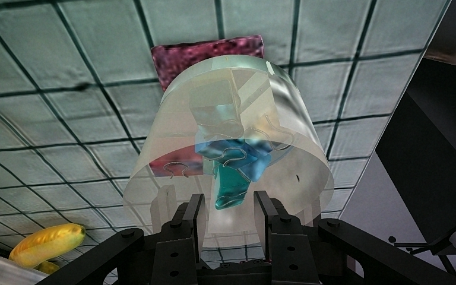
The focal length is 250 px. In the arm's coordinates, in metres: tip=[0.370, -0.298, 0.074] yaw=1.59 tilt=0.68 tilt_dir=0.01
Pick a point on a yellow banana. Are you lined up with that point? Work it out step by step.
Yellow banana: pixel (41, 243)
Spot straight below the gripper: (229, 190)
Error right in the image ≈ -0.203 m
Error up in the image ≈ -0.132 m
Image right, in the arm's axes = (cos(yaw), sin(yaw)) = (cos(1.59), sin(1.59)) = (-0.019, 1.000)
Image up, in the arm's axes = (-sin(yaw), cos(yaw)) = (-1.000, -0.019)
Move = error right × image right + error up × image up = -0.203 × (-0.019, 1.000) + (-0.132) × (-1.000, -0.019) = (0.136, -0.200) m
Target = tip + move = (0.370, -0.298) + (0.136, -0.200) = (0.506, -0.498) m
Distance to move = √(0.136² + (-0.200)²) = 0.242 m
Lined up (within 0.02 m)? 0.242 ≥ 0.02, so no
